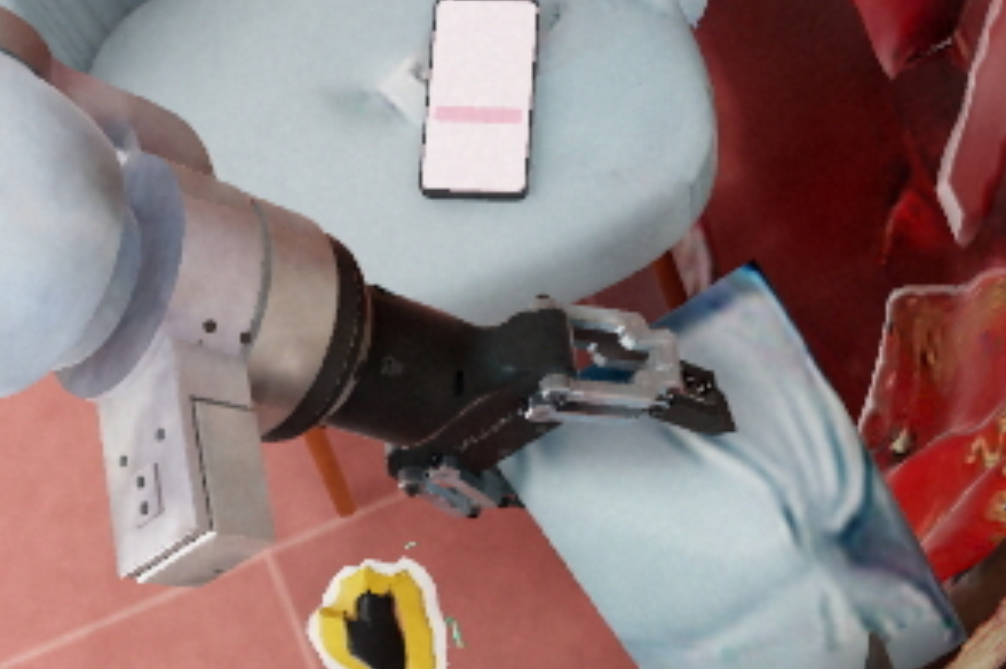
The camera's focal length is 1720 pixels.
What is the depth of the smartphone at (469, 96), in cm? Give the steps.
Real span: about 8.7 cm
Endpoints: (426, 93), (534, 101)
Apparent span = sqrt((534 - 426)^2 + (101 - 93)^2) = 108 px
Depth = focal length * real span / apparent span = 1720 * 8.7 / 108 = 138.6 cm
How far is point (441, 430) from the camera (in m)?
0.578
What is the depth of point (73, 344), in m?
0.467
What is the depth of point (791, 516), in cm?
66.5
